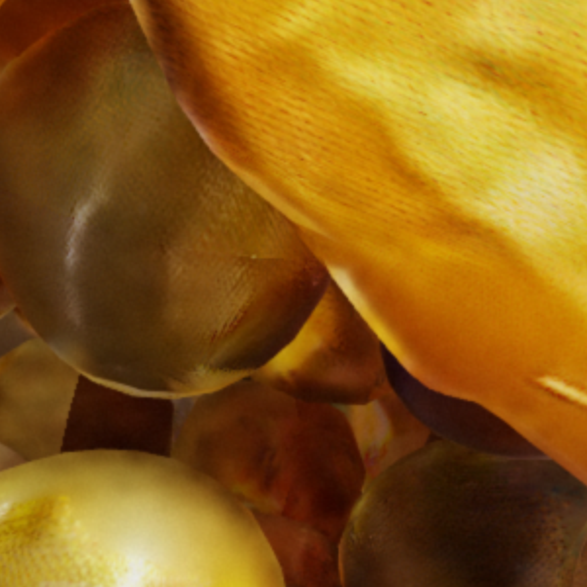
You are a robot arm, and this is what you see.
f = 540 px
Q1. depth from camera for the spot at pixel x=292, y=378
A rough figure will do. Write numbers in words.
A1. twenty-five centimetres

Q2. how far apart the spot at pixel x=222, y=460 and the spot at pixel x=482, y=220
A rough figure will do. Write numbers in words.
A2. twenty centimetres

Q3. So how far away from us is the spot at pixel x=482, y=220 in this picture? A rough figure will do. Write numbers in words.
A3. nine centimetres

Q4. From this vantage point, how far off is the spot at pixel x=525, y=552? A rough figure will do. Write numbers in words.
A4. seventeen centimetres

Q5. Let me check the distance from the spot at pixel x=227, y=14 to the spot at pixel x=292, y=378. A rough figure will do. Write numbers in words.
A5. nineteen centimetres

